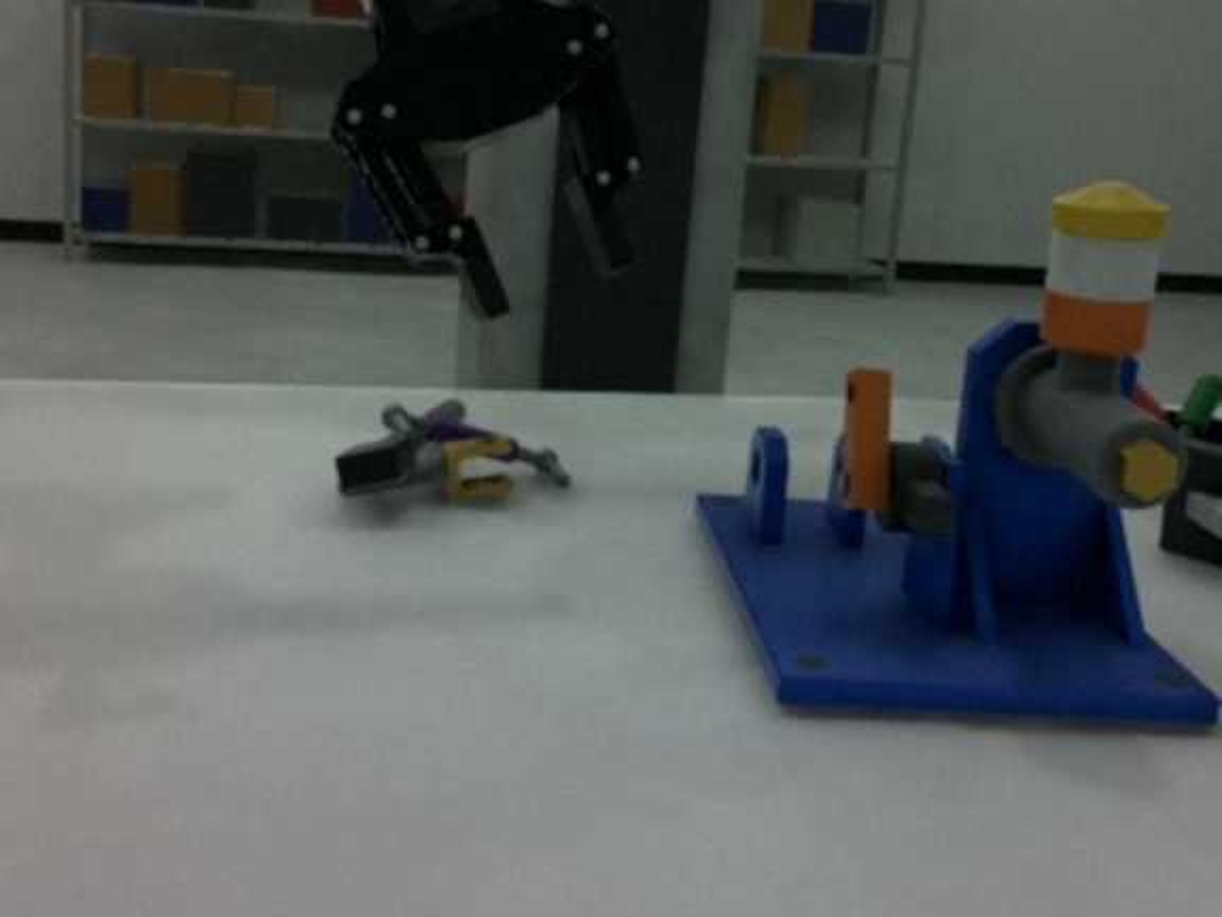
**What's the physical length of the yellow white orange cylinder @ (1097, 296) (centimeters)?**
4.6

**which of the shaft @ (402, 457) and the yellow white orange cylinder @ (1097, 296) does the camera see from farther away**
shaft

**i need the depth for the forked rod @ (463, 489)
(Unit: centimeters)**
50.2

